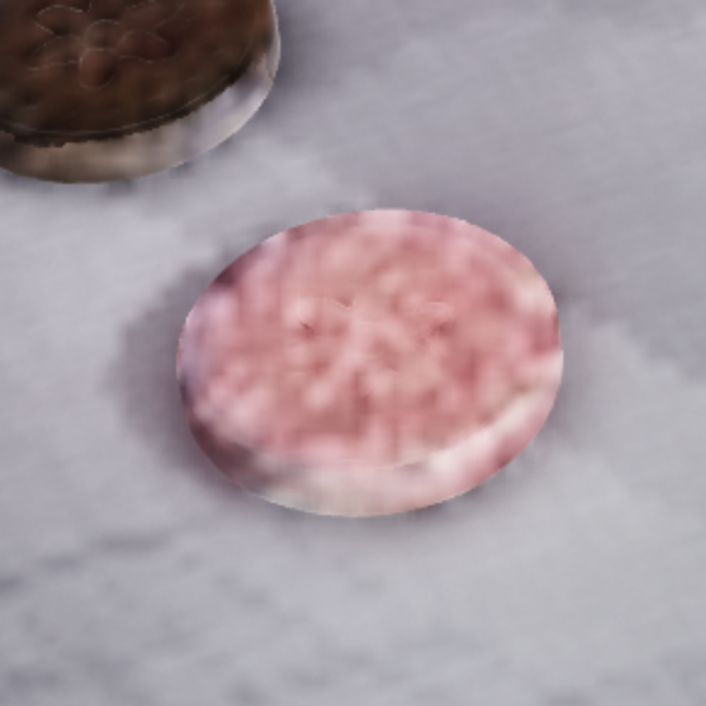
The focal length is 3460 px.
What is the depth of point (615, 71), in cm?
45.0
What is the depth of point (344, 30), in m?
0.46
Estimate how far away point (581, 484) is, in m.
0.39
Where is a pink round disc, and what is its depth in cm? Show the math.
Position in the image: (344, 421)
Endpoints: (181, 394), (560, 331)
Span in pixels = sqrt((560 - 181)^2 + (394 - 331)^2) = 384 px
Actual span ≈ 4.5 cm
Depth = focal length * actual span / span in pixels = 3460 * 4.5 / 384 = 40.5 cm
